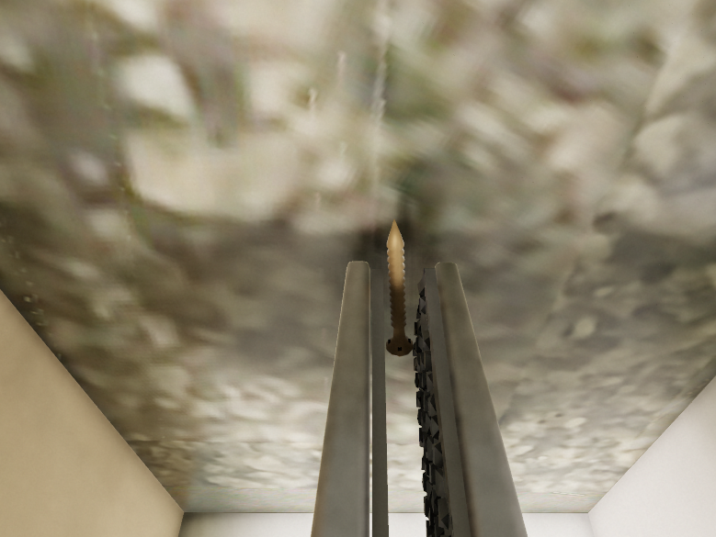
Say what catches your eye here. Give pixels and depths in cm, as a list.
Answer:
- small brass screw (394, 246): 8.7 cm

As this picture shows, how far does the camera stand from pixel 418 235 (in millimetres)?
103

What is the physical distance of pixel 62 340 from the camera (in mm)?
134

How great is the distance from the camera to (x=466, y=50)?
0.246 feet

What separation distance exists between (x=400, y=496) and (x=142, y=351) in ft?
0.428

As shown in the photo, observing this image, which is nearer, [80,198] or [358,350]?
[358,350]

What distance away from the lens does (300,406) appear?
0.517 ft

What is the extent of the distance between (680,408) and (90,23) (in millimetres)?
178

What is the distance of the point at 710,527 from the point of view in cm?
14.2

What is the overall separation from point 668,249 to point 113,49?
0.109 meters

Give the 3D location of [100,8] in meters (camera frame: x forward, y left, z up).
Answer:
(0.072, 0.036, 0.037)

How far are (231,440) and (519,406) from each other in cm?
9.7

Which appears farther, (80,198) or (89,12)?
(80,198)

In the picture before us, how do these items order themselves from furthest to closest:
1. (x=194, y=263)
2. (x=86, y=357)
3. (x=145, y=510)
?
(x=145, y=510)
(x=86, y=357)
(x=194, y=263)

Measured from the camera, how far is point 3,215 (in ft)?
0.335

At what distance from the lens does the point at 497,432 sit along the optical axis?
6.8 centimetres

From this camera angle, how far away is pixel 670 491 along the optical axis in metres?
0.161

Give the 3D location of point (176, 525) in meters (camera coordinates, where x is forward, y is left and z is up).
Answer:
(0.222, 0.078, -0.111)
